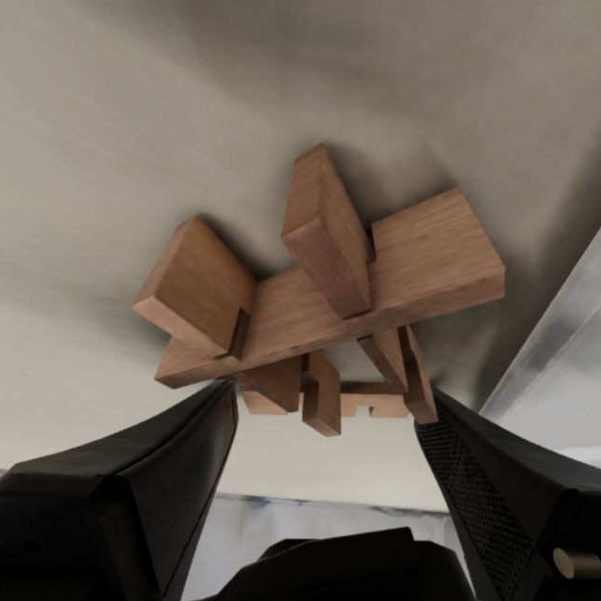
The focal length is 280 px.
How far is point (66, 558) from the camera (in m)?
0.052
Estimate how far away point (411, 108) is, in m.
0.044
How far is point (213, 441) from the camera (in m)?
0.091
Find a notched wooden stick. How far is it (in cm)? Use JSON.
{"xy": [343, 258], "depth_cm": 3.8}
